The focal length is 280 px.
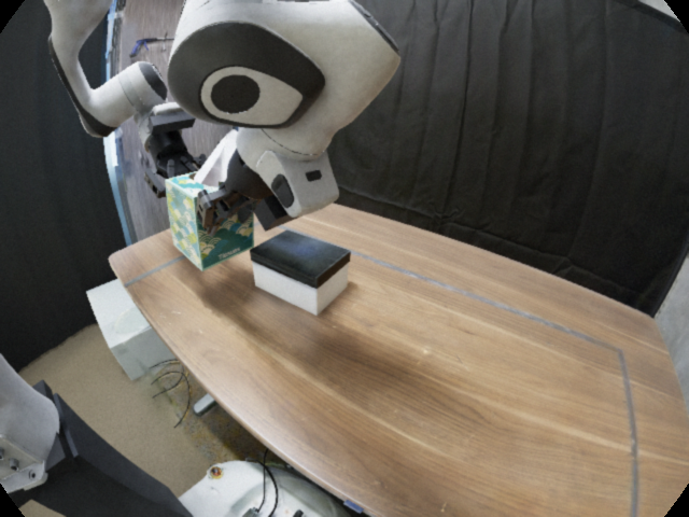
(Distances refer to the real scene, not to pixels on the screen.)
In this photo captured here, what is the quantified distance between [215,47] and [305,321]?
43.5cm

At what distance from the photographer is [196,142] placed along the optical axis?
1802mm

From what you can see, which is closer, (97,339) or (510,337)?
(510,337)

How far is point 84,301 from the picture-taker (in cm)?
131.5

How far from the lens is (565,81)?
450 millimetres

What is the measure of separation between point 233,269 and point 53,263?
1.62 metres

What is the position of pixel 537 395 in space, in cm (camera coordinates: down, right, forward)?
(22.0, 30.9, 34.3)

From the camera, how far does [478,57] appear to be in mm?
553

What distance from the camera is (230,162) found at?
289 millimetres

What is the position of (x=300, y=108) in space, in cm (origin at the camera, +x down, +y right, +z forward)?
(-10.7, -3.1, 18.1)

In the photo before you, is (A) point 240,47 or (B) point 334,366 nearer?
(A) point 240,47

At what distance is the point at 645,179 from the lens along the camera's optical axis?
16.04 inches

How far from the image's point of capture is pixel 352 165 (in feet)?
2.97

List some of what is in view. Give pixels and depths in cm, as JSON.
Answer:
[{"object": "black box lid", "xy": [304, 268], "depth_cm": 47.8}]

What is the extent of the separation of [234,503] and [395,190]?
41.24 inches

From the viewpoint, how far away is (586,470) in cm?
21.2

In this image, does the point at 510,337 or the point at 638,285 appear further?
the point at 638,285

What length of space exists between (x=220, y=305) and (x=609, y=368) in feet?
2.62
